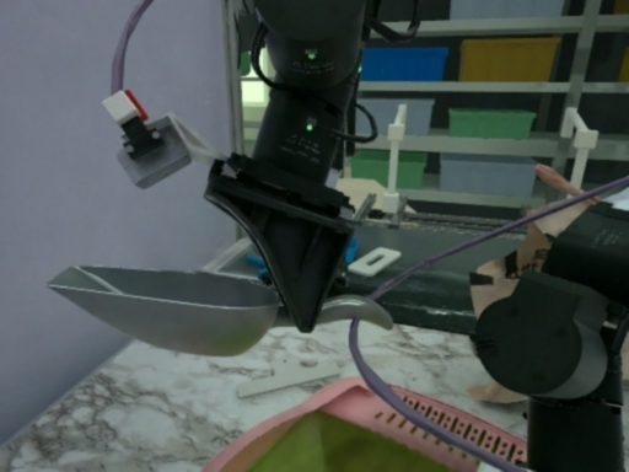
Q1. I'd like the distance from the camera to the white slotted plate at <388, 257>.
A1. 0.995 m.

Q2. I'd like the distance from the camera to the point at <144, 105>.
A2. 0.719 m.

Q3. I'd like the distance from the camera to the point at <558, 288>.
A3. 0.229 m.

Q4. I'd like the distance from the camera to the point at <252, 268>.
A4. 0.946 m.

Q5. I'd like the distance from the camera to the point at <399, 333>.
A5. 0.702 m.

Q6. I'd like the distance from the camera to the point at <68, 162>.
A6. 0.579 m.

